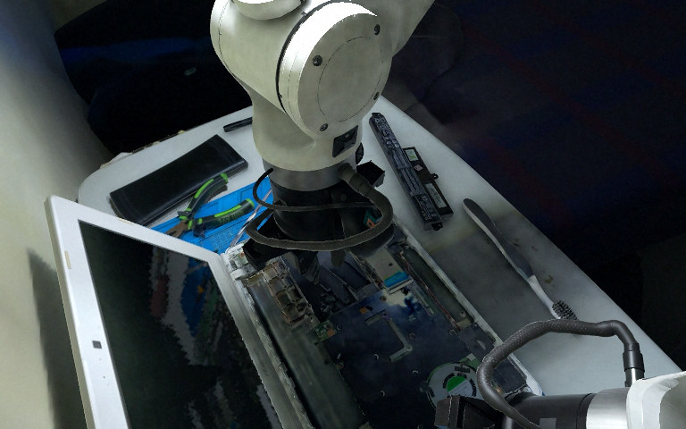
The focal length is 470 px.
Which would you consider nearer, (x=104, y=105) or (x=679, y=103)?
(x=679, y=103)

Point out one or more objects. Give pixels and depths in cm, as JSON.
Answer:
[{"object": "green black pliers", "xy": [224, 217], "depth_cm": 56.9}, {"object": "black laptop battery", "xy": [422, 189], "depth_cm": 57.5}]

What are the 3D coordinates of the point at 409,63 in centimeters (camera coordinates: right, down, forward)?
(15.5, -35.1, 109.1)

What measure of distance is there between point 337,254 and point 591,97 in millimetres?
850

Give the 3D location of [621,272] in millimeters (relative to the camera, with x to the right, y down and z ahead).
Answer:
(730, 151, 1226)

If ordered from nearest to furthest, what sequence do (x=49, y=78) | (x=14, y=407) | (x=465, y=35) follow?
(x=14, y=407)
(x=49, y=78)
(x=465, y=35)

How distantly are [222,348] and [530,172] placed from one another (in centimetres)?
71.6

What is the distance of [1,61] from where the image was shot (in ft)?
2.066

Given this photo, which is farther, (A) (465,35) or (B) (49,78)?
(A) (465,35)

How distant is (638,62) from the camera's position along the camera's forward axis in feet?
3.660

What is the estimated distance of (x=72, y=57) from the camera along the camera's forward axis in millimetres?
1257

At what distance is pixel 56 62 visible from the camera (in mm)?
1143

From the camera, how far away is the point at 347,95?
0.272 meters

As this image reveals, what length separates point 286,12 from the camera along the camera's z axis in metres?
0.249

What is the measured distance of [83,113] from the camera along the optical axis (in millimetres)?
1185

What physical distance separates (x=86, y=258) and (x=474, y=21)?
1.213 meters

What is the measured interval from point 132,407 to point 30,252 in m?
0.212

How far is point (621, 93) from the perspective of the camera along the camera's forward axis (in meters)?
1.047
